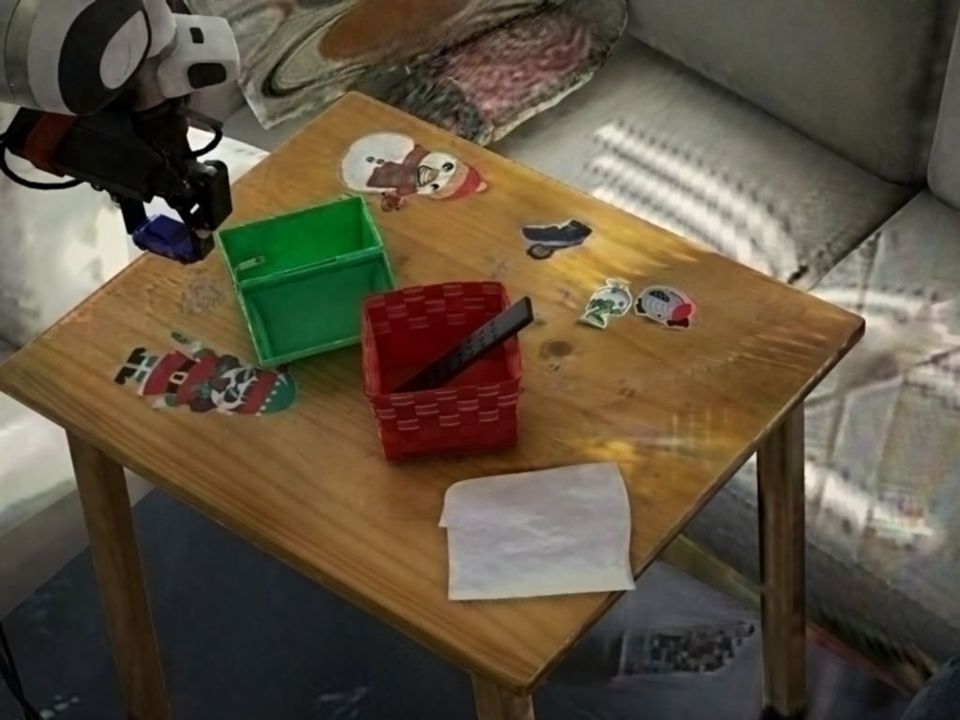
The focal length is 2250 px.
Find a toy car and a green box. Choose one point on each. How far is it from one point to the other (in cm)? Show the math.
Toy car: pixel (174, 244), depth ≈ 192.9 cm
Green box: pixel (309, 291), depth ≈ 201.3 cm
Offset across the image ≈ 11.6 cm
Depth offset = 201.3 − 192.9 = 8.4 cm
Distance = √(offset across the image² + depth offset²) = √(11.6² + 8.4²) = 14.3 cm
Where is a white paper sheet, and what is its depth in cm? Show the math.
Pixel: (519, 530)
Edges: (448, 539), (630, 525)
Size in pixels = √((630 − 448)² + (539 − 525)²) = 183 px
Actual size ≈ 14.9 cm
Depth = focal length × actual size / size in pixels = 2250 × 14.9 / 183 = 183.2 cm
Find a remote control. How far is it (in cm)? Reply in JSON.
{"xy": [426, 380], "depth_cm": 191.4}
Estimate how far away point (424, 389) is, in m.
1.91
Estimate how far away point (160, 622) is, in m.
2.48
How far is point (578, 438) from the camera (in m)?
1.91
